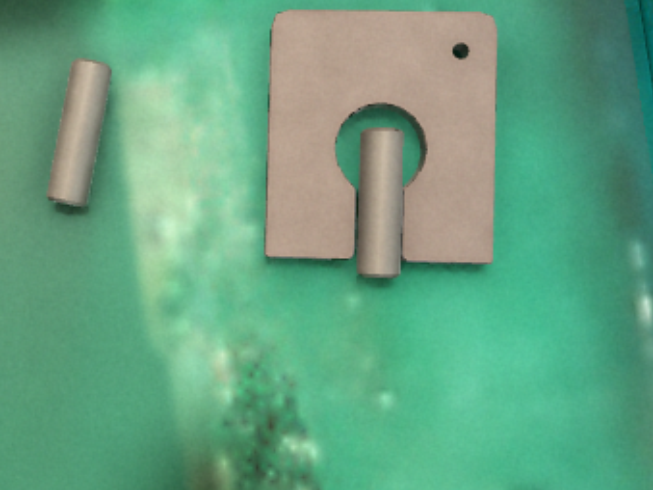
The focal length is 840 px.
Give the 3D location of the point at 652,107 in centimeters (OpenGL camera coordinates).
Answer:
(7.1, 3.1, -20.3)

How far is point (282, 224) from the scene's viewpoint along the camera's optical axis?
188mm

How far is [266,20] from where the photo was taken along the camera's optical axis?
0.195 metres

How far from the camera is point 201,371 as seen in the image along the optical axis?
19.3cm

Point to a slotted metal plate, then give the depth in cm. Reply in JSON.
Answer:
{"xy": [442, 89], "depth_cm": 19.2}

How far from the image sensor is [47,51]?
0.190m

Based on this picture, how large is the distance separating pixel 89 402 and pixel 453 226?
0.092 metres

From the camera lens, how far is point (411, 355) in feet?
0.651

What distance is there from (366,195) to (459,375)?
4.7 centimetres

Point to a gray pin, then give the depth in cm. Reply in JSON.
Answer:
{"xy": [372, 232], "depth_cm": 18.8}

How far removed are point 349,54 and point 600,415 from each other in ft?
0.323

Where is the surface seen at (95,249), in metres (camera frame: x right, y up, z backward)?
(-0.054, -0.001, -0.191)

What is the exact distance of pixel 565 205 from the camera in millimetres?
202

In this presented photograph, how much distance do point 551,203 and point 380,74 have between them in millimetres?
49

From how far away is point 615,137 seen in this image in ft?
0.668

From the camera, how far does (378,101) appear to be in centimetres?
19.1
